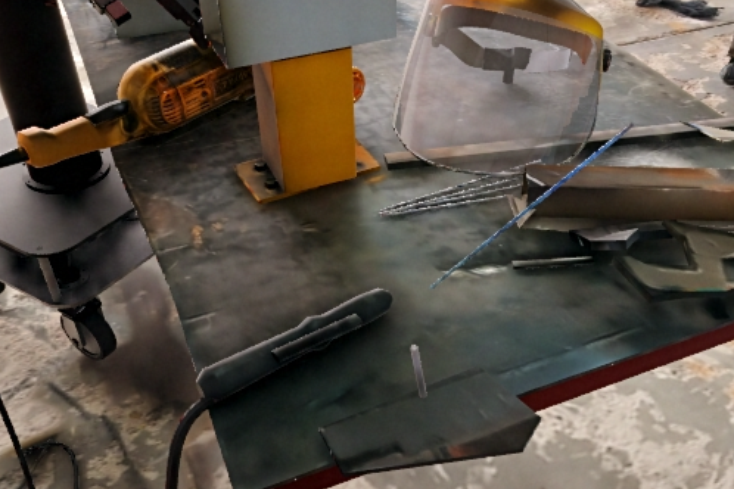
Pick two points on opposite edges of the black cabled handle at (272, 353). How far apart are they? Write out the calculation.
Physical span: about 22.4 cm
Edge pixels: (198, 391), (391, 294)
Span in pixels = sqrt((391 - 198)^2 + (391 - 294)^2) = 216 px
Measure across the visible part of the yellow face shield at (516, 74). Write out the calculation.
Physical span: about 27.3 cm
Edge pixels: (410, 48), (599, 95)
Span in pixels = sqrt((599 - 410)^2 + (95 - 48)^2) = 195 px
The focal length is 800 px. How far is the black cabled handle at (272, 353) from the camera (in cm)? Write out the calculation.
Depth = focal length * physical span / span in pixels = 800 * 22.4 / 216 = 83.0 cm
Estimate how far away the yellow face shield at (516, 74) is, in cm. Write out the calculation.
Depth = focal length * physical span / span in pixels = 800 * 27.3 / 195 = 112.0 cm
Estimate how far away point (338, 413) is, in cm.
76.7
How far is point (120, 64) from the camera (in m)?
1.32
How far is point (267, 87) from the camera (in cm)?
96.0
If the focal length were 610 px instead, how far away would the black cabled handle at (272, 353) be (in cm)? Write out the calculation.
Depth = focal length * physical span / span in pixels = 610 * 22.4 / 216 = 63.3 cm
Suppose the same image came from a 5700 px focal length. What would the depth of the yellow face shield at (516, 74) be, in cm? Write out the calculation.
Depth = focal length * physical span / span in pixels = 5700 * 27.3 / 195 = 798.0 cm
